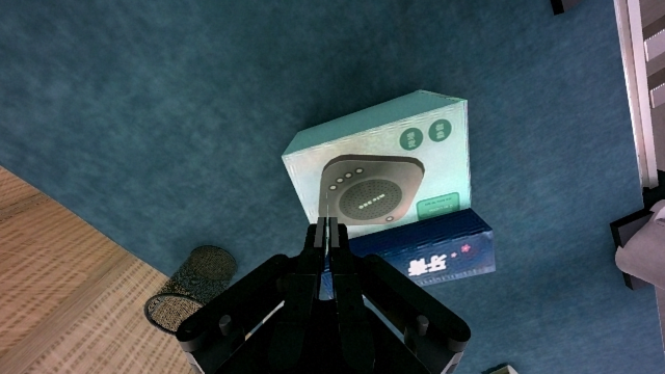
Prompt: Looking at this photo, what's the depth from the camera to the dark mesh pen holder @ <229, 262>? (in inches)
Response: Looking through the camera, the dark mesh pen holder @ <229, 262> is about 14.5 inches away.

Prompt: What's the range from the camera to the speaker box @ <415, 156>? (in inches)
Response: The speaker box @ <415, 156> lies at roughly 7.7 inches from the camera.

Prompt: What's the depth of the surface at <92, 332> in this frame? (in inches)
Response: The depth of the surface at <92, 332> is 25.4 inches.

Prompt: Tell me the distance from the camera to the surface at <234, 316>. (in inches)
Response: From where the picture was taken, the surface at <234, 316> is about 4.1 inches away.

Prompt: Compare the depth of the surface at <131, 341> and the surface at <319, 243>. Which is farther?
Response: Of the surface at <131, 341> and the surface at <319, 243>, the one with the larger depth is the surface at <131, 341>.

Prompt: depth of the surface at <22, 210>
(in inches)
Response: The surface at <22, 210> is at a depth of 33.8 inches.

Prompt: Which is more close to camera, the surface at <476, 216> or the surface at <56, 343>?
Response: Looking at the surface at <476, 216> and the surface at <56, 343>, what sits nearer the lens is the surface at <476, 216>.

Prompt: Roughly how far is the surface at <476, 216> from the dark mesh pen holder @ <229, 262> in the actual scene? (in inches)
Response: The surface at <476, 216> and the dark mesh pen holder @ <229, 262> are 14.1 inches apart.

